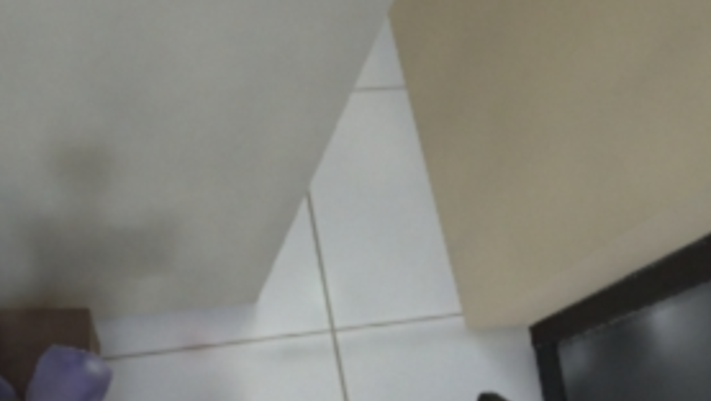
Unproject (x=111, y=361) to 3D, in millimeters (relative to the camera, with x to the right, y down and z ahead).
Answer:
(-407, 264, 957)

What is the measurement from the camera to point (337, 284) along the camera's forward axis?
1149mm

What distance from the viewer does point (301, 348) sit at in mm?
1071

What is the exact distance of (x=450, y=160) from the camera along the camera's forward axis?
1.233 meters

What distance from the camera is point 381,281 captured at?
117.9cm

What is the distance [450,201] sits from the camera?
1235mm

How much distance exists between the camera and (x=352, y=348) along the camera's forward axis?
3.612 ft

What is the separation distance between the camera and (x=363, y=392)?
3.510 ft

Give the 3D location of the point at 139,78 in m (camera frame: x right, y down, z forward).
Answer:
(-0.176, -0.096, 0.495)

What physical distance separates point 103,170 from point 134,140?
0.201 ft

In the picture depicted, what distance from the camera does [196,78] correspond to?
513 millimetres

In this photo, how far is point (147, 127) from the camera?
1.817ft

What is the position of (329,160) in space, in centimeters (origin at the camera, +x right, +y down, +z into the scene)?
(-6.4, -7.2, 126.6)
